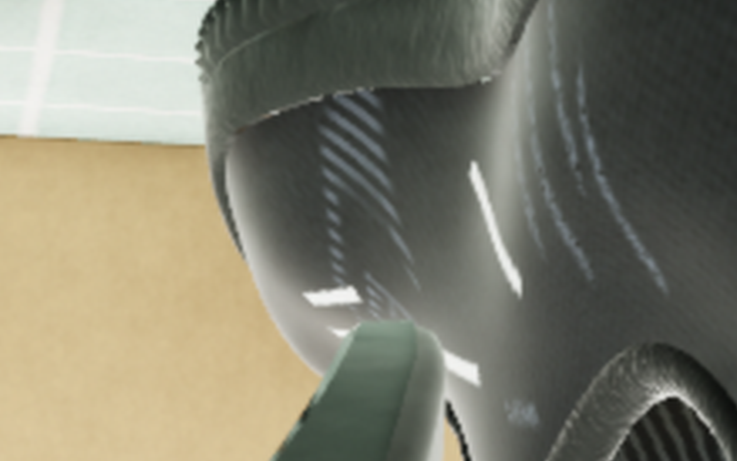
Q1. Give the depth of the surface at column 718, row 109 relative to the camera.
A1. 18.2 cm.

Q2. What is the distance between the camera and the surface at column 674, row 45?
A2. 18.8 cm.

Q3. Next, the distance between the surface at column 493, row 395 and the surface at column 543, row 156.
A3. 4.2 cm.

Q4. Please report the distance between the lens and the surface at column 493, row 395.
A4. 24.9 cm.

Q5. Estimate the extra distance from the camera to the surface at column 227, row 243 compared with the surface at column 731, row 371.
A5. 24.2 cm.

